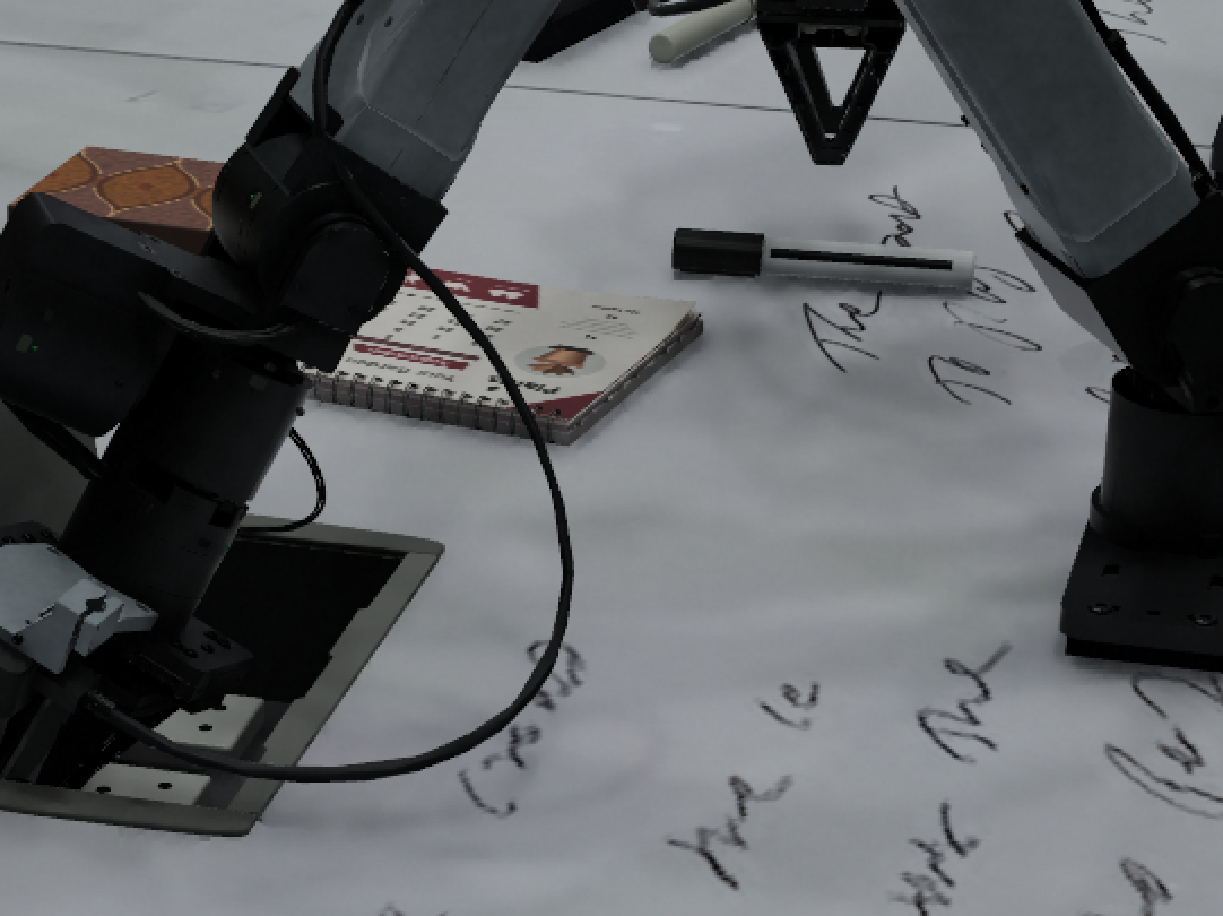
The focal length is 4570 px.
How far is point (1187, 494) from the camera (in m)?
1.768
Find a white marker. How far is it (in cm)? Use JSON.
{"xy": [744, 254], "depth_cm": 211.4}
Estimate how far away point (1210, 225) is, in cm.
171.3
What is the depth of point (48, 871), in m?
1.587
